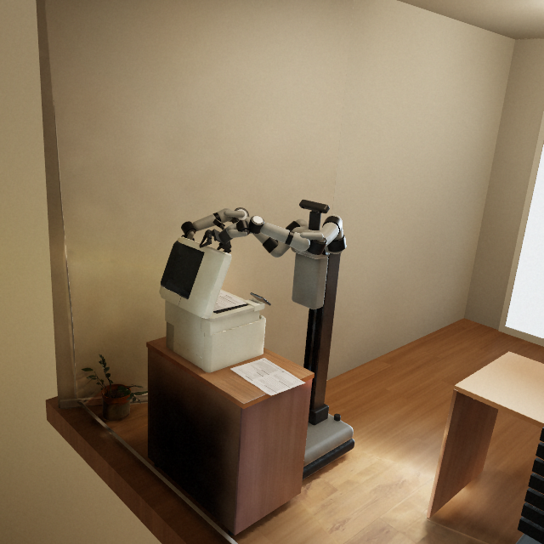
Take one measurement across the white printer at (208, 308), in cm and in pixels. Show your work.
Real size ≈ 54.2 cm
Edge pixels: (159, 292), (265, 328)
Apparent size = √((265 − 159)² + (328 − 292)²) = 112 px
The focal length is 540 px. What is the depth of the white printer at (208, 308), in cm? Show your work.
Depth = focal length × real size ÷ apparent size = 540 × 54.2 ÷ 112 = 261.3 cm
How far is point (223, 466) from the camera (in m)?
2.45
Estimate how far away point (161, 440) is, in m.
2.82
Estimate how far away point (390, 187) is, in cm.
396.0
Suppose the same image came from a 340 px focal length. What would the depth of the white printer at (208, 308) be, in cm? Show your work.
Depth = focal length × real size ÷ apparent size = 340 × 54.2 ÷ 112 = 164.5 cm
